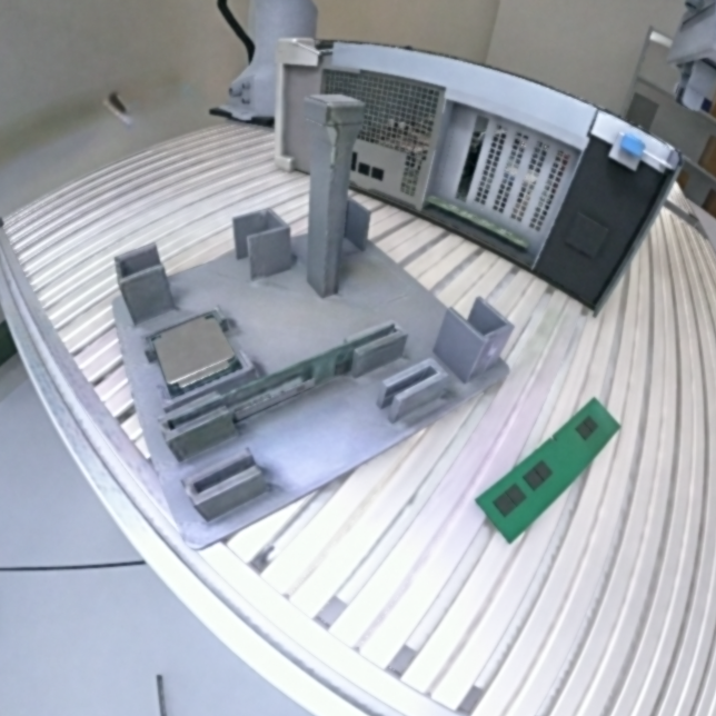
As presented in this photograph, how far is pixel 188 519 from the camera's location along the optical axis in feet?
0.511

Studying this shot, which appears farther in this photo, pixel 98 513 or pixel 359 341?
pixel 98 513

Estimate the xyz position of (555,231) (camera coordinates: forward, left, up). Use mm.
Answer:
(295, -176, 116)

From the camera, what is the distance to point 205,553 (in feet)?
0.496

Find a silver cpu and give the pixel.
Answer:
(194,345)

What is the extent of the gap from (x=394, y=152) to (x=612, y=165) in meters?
0.212

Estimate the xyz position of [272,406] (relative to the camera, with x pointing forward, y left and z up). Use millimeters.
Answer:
(204, 47, -26)

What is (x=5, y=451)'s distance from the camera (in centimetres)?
90.0

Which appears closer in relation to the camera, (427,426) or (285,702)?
(427,426)

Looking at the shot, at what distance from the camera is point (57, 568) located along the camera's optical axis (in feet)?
2.314

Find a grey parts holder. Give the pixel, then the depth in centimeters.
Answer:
(268, 270), 27.6 centimeters

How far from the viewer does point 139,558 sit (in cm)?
79.5

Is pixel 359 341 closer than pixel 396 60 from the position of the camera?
Yes

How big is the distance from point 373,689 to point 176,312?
255 millimetres

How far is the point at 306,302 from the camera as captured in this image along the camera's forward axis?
26.4 centimetres

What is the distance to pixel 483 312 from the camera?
227 millimetres

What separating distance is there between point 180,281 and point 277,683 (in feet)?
0.886

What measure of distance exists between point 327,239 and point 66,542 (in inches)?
45.43

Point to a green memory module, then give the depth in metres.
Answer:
(321, 366), 0.205 metres

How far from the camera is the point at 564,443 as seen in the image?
0.208m
